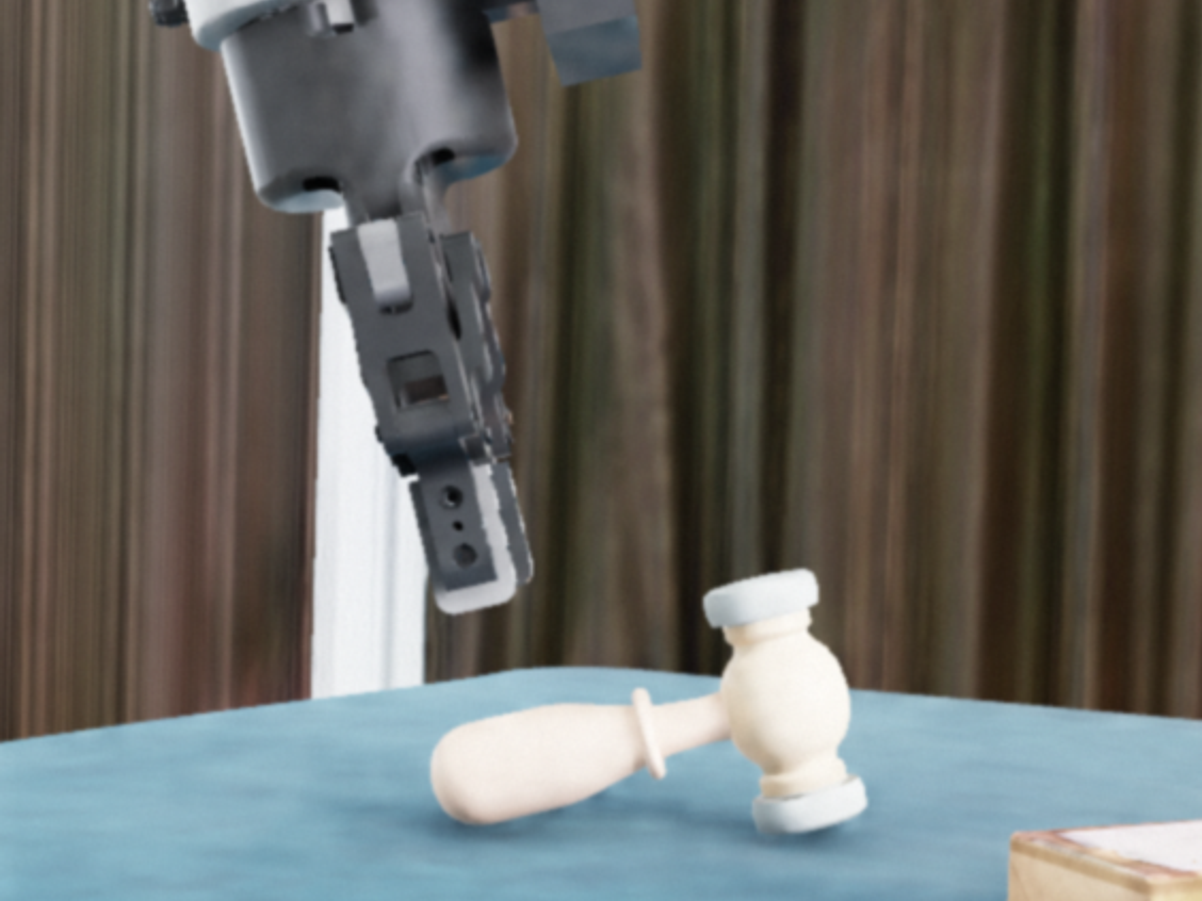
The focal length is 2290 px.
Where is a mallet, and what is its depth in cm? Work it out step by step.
Location: (510, 755)
Endpoints: (434, 791), (847, 688)
Apparent span = √((847 − 434)² + (791 − 688)²) = 426 px
True span ≈ 12.0 cm
Distance from the camera = focal length × true span ÷ apparent span = 2290 × 12.0 ÷ 426 = 64.5 cm
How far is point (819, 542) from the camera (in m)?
1.103
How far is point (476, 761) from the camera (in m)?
0.647
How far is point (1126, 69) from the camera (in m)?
1.062
